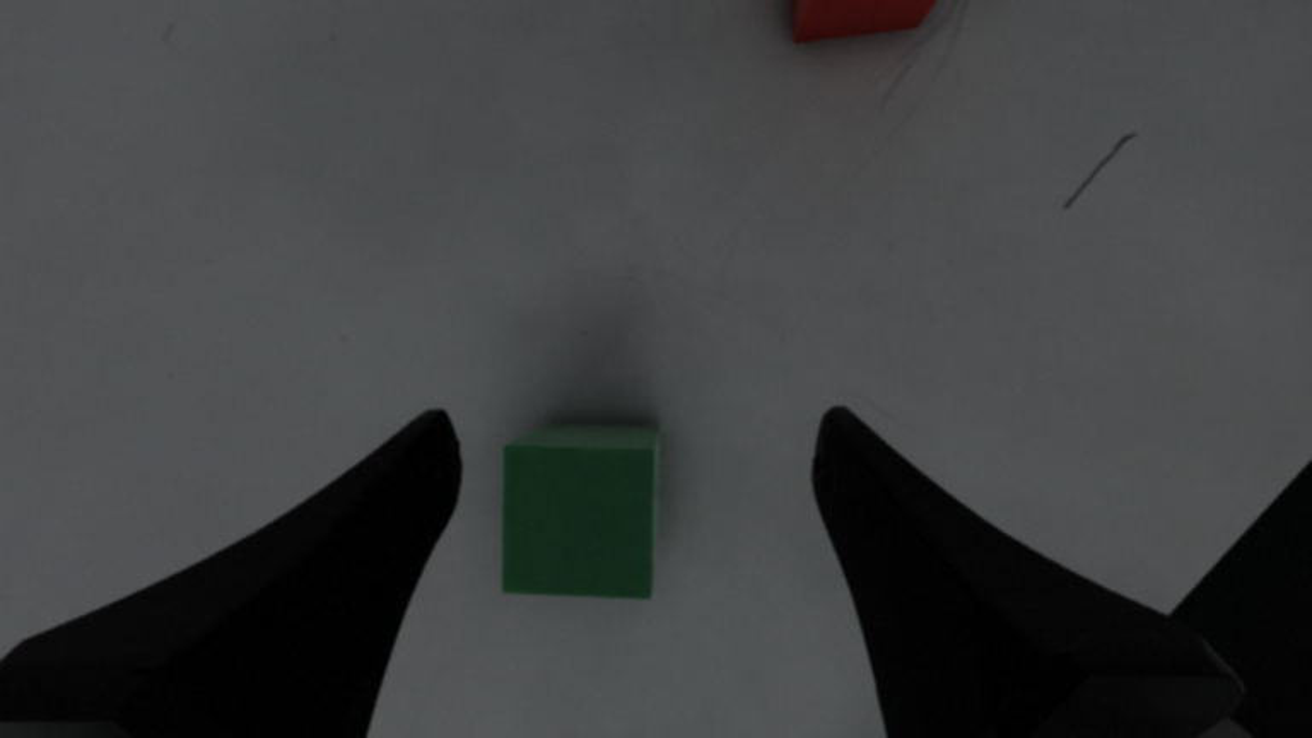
Camera distance of the green cube at (566,509)? Tell me briefly.
Estimated at 15.9 cm.
Teleop here, how wide is the green cube at (566,509) so I can set the jaws? Tell me briefly.
5.1 cm, roughly.
